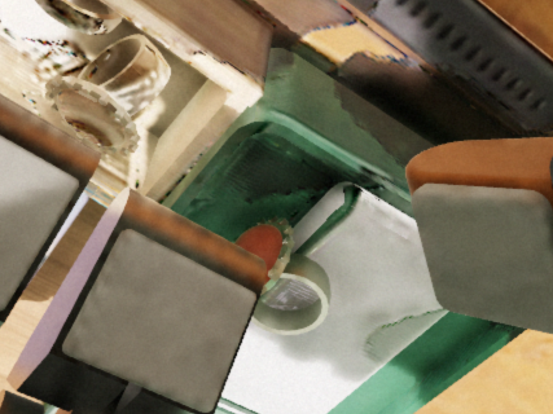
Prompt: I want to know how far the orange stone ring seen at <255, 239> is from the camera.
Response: Roughly 16.9 cm from the viewpoint.

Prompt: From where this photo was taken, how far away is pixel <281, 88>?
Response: That's 16.7 cm.

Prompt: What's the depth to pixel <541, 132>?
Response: Depth: 19.8 cm.

